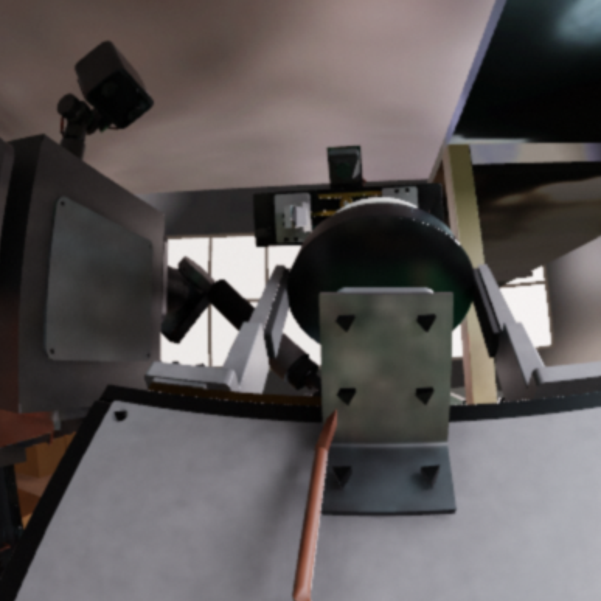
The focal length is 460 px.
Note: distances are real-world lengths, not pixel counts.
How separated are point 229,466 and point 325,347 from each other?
3.6 centimetres

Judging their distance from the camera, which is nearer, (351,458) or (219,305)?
(351,458)

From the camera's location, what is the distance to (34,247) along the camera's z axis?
415 millimetres

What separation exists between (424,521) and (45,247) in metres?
0.463

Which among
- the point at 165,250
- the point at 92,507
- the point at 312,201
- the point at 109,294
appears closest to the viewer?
the point at 92,507

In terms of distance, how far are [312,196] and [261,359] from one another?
0.732 ft

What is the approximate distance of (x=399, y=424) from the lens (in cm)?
9.5

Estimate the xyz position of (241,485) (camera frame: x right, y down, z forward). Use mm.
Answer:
(-14, 40, 94)

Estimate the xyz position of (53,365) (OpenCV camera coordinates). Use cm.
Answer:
(-26.2, 7.9, 44.0)

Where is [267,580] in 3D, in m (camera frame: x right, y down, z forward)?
(-0.008, 0.053, 0.076)

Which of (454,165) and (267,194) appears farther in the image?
(454,165)

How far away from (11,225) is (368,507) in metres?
0.459

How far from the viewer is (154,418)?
0.111 m

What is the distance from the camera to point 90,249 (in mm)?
506

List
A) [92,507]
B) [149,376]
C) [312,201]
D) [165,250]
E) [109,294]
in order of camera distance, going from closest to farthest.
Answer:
[92,507]
[149,376]
[312,201]
[109,294]
[165,250]

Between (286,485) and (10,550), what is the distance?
817mm

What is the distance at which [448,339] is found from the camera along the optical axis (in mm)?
90

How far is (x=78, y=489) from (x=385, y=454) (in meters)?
0.070

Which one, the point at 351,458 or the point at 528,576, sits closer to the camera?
the point at 528,576

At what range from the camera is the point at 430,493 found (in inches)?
3.36

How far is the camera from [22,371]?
0.393m

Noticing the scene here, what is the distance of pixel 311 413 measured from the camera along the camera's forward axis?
110 millimetres

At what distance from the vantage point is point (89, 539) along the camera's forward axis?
0.082m
